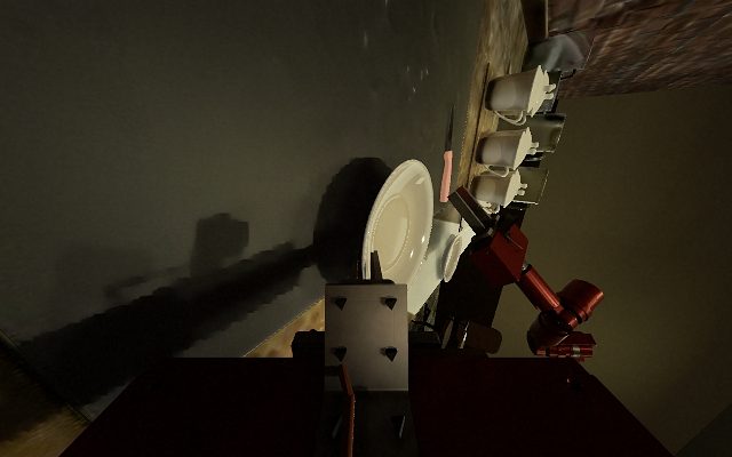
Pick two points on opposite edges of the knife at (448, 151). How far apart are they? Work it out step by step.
Actual size ~ 17.9 cm
Edges: (444, 201), (453, 105)
Size in the image = sqrt((453 - 444)**2 + (201 - 105)**2) = 96 px
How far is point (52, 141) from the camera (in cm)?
8.3
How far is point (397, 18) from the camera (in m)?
0.22
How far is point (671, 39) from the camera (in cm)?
94.2
